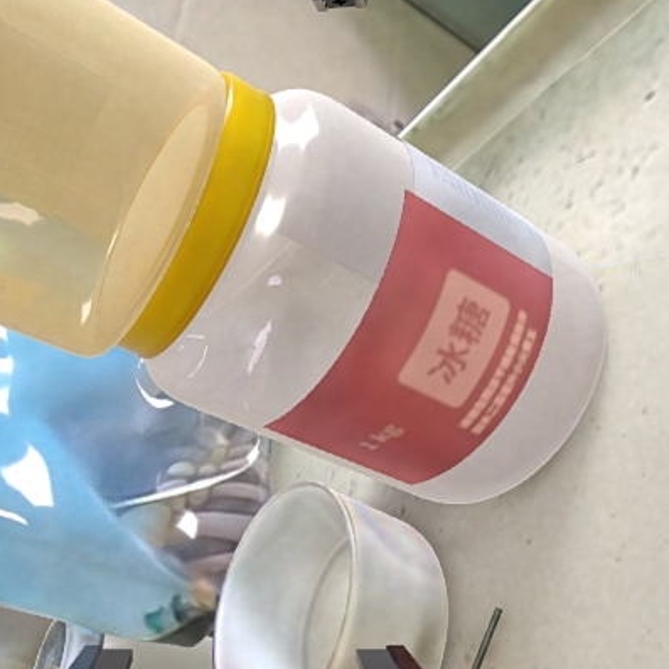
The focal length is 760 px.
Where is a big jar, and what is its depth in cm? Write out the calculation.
Pixel: (408, 378)
Opposite edges: (328, 461), (463, 178)
Size in the image = sqrt((463 - 328)^2 + (461 - 178)^2) = 314 px
Actual size ≈ 12.5 cm
Distance from the camera = focal length * actual size / size in the image = 760 * 12.5 / 314 = 30.3 cm
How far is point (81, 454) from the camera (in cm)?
45.2
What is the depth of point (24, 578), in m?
0.413
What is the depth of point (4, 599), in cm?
41.8
